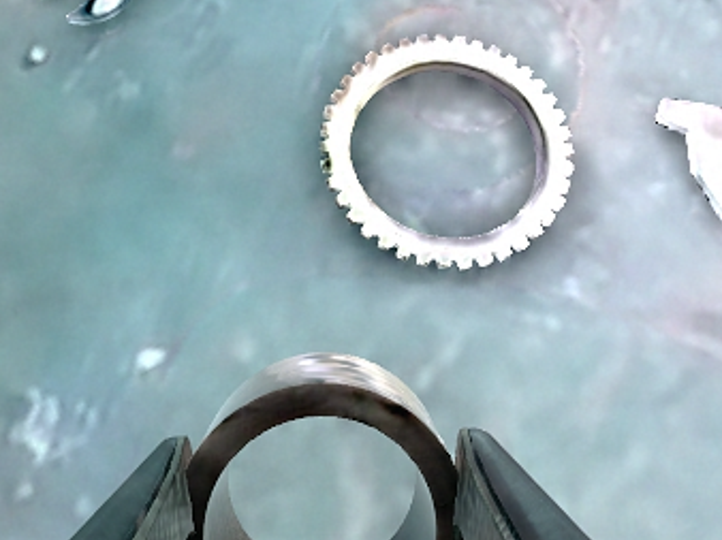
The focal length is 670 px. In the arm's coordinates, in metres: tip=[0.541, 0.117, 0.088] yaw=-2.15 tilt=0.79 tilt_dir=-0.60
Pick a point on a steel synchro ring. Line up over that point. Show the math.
Steel synchro ring: pixel (464, 246)
Spot straight below the gripper: (318, 461)
Offset right in the picture ≈ 0.044 m
Offset up in the picture ≈ 0.059 m
Picture right, in the arm's axes = (cos(yaw), sin(yaw)) = (cos(-2.15), sin(-2.15)) = (-0.547, -0.837)
Picture up, in the arm's axes = (-sin(yaw), cos(yaw)) = (0.837, -0.547)
Move = offset right × picture right + offset up × picture up = 0.044 × (-0.547, -0.837) + 0.059 × (0.837, -0.547) = (0.025, -0.069) m
Target = tip + move = (0.541, 0.117) + (0.025, -0.069) = (0.566, 0.048) m
Length of the move = √(0.025² + (-0.069)²) = 0.073 m
Lined up before moving (within 0.02 m)? 0.073 ≥ 0.02, so no
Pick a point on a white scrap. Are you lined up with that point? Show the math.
White scrap: pixel (712, 131)
Spot straight below the gripper: (318, 461)
Offset right in the picture ≈ 0.133 m
Offset up in the picture ≈ 0.099 m
Picture right, in the arm's axes = (cos(yaw), sin(yaw)) = (cos(-2.15), sin(-2.15)) = (-0.547, -0.837)
Picture up, in the arm's axes = (-sin(yaw), cos(yaw)) = (0.837, -0.547)
Move = offset right × picture right + offset up × picture up = 0.133 × (-0.547, -0.837) + 0.099 × (0.837, -0.547) = (0.010, -0.165) m
Target = tip + move = (0.541, 0.117) + (0.010, -0.165) = (0.551, -0.048) m
Length of the move = √(0.010² + (-0.165)²) = 0.165 m
Lined up (within 0.02 m)? 0.165 ≥ 0.02, so no
